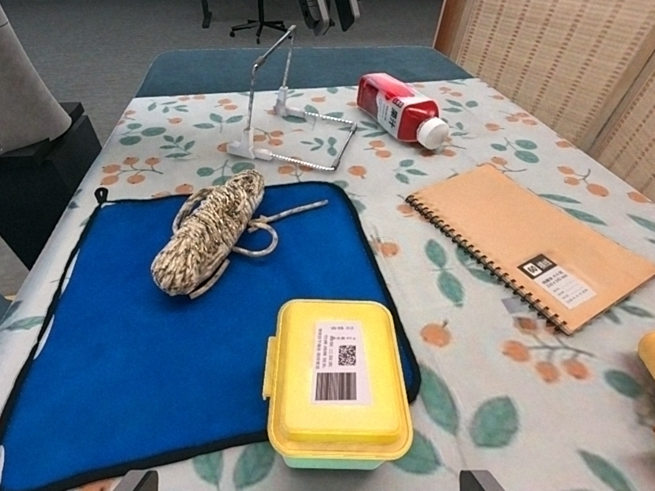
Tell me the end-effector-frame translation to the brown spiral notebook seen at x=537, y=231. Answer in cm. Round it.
right: 25 cm; up: 9 cm; forward: 26 cm
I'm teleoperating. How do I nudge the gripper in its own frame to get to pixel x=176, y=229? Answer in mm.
left: 138 mm; up: 95 mm; forward: 242 mm
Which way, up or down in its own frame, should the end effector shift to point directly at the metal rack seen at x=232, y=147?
up
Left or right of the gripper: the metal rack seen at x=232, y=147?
left
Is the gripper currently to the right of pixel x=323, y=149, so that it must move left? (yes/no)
no
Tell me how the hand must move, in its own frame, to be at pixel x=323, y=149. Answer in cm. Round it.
right: 2 cm; up: 22 cm; forward: 38 cm
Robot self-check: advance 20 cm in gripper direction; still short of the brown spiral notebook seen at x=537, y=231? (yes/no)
yes
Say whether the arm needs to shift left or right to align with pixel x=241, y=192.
left
